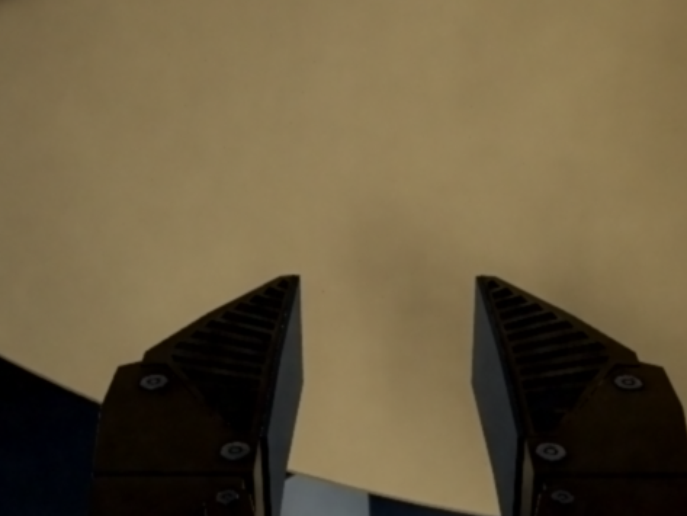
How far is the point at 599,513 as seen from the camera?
4.98 inches

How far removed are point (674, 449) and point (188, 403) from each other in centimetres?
7.9

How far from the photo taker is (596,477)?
0.445 feet

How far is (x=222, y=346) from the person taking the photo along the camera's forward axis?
17.5cm

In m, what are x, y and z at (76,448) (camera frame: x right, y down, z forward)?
(-0.214, 0.154, 0.754)

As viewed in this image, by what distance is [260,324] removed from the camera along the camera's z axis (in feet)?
0.61

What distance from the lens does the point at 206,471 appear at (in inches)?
5.43

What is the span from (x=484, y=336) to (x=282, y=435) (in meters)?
0.05

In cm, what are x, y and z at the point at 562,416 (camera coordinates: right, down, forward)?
(3.6, 2.6, 15.2)

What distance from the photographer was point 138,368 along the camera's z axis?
169mm

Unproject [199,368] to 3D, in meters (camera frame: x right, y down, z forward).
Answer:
(-0.026, 0.020, 0.168)

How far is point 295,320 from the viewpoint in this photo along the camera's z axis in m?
0.20

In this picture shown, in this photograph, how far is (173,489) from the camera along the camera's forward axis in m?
0.13

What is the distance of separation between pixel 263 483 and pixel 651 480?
60mm

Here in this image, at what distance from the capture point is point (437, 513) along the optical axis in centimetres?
57.8
